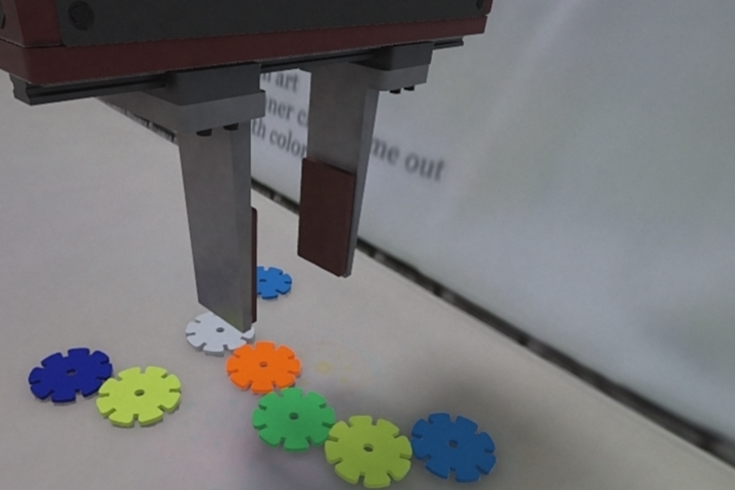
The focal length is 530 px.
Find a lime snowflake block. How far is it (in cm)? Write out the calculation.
Location: (115, 392)
Edges: (96, 400), (174, 392)
Span in the image = sqrt((174 - 96)^2 + (400 - 392)^2) = 78 px
Actual span ≈ 3.1 cm
Depth = focal length * actual span / span in the image = 530 * 3.1 / 78 = 21.1 cm
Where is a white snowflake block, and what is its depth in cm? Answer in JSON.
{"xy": [228, 337], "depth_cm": 25.6}
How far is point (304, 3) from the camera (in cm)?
12.5
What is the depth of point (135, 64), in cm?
10.0
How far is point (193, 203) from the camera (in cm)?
16.2
